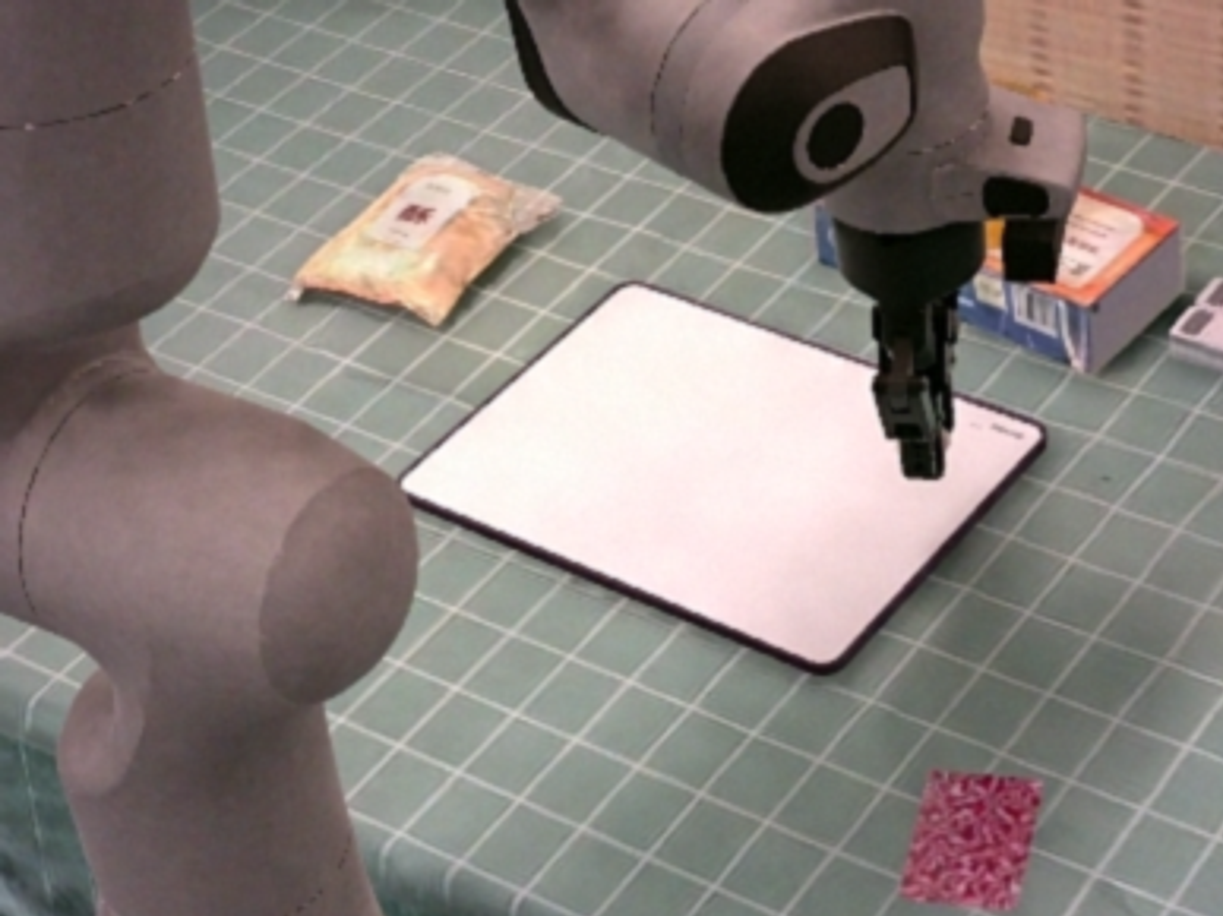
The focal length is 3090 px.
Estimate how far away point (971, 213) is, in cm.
146.3
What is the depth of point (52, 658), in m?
1.65
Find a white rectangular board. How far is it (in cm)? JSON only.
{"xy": [753, 529], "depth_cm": 166.8}
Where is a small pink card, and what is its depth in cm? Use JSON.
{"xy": [946, 854], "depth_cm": 148.4}
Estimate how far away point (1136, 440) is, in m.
1.71
